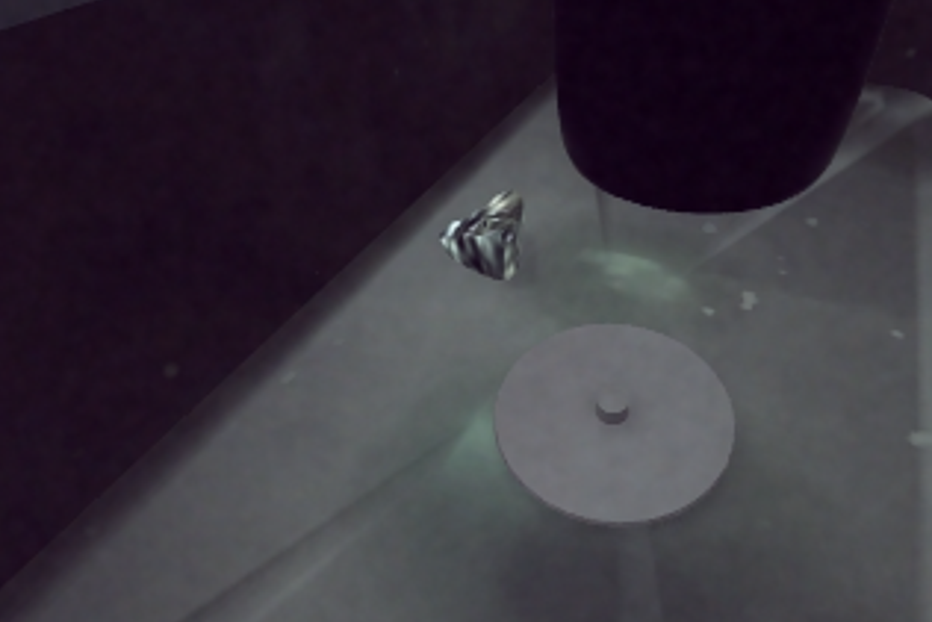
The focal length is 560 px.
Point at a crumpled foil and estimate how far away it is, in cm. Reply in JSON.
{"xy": [491, 225], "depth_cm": 30.6}
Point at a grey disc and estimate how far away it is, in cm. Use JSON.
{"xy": [588, 414], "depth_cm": 25.7}
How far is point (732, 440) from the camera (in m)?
0.242
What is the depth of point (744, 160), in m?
0.329
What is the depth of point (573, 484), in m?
0.231
